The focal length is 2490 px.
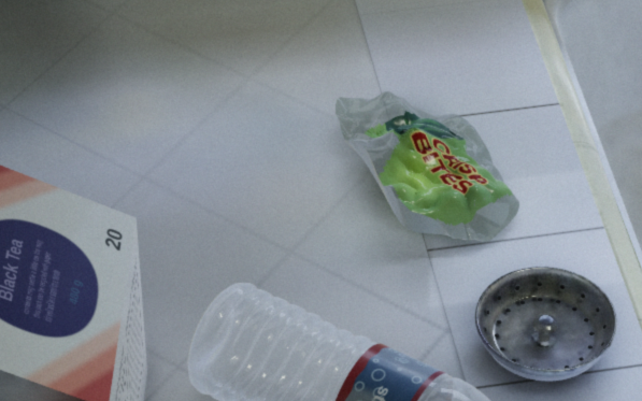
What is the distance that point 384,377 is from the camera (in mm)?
1325

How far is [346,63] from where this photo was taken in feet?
5.245

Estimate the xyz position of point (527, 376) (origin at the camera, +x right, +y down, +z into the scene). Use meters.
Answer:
(0.115, 0.098, 1.392)

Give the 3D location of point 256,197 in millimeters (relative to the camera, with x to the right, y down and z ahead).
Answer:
(-39, -2, 1514)

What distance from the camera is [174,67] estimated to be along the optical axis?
1596 millimetres

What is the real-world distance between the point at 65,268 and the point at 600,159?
41.5cm

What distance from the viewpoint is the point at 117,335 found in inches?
49.81

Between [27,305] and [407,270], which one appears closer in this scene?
[27,305]

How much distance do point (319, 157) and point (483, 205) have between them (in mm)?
118

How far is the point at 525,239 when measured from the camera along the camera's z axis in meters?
1.489

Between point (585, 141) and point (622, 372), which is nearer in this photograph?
point (622, 372)

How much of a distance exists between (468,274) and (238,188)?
0.508 ft

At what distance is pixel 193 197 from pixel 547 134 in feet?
0.741

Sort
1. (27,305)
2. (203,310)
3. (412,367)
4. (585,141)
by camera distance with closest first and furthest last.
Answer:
(27,305) → (412,367) → (203,310) → (585,141)

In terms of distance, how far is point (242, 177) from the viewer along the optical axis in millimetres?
1525

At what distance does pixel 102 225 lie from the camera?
4.296 ft

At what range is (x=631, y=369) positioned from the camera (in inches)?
55.78
